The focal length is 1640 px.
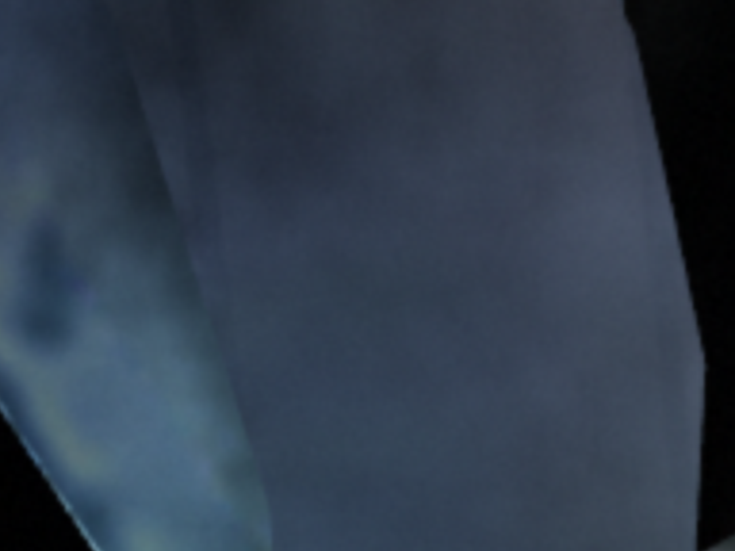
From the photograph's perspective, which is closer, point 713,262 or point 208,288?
point 208,288

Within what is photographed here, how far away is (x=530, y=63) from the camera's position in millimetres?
221

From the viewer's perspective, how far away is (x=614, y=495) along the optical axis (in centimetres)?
22.3

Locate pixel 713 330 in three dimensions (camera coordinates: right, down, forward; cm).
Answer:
(5.8, 0.9, 27.1)

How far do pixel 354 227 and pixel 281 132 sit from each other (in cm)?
1.6

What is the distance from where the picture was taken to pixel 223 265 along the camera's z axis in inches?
8.78

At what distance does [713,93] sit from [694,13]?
1.5 centimetres

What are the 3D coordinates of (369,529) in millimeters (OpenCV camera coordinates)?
(0, 35, 224)

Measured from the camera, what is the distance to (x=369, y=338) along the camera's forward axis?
0.731ft

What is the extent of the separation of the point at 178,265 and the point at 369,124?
0.05 m

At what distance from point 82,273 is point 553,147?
7.7 cm

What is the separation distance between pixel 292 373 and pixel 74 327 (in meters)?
0.05

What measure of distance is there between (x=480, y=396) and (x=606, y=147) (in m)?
0.04

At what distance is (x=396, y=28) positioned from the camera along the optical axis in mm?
221

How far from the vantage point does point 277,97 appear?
0.22 m

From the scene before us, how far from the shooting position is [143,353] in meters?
0.25

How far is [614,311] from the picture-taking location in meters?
0.22

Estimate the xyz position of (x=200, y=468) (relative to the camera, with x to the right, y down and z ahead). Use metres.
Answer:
(-0.026, 0.030, 0.256)

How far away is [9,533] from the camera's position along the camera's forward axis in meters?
0.28
